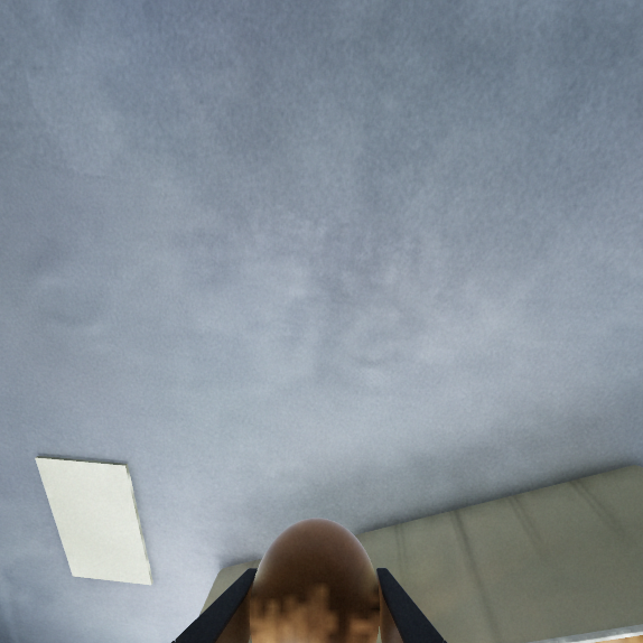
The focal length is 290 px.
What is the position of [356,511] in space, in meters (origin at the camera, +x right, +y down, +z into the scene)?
(0.024, 0.125, 0.186)

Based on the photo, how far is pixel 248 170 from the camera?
14.5 centimetres

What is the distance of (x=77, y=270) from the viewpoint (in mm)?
171

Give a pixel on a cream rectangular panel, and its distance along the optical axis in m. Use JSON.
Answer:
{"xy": [98, 524], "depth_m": 0.217}

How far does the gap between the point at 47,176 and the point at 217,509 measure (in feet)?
0.723

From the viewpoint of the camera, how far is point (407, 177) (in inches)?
5.34

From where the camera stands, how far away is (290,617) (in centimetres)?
7.7

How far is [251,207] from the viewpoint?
0.149m

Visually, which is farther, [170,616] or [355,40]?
[170,616]

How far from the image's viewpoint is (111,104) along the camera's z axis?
14.7 cm

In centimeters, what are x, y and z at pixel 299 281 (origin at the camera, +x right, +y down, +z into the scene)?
(-1.1, -2.1, 15.5)

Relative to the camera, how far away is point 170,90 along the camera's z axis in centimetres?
14.2

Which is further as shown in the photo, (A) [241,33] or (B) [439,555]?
(B) [439,555]

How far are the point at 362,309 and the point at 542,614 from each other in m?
0.153

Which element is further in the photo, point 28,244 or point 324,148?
point 28,244

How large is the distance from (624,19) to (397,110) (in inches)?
3.56

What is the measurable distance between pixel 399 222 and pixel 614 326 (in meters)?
0.120

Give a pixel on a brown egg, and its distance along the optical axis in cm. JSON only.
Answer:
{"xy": [297, 635], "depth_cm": 7.5}

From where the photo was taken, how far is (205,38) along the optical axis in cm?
13.5
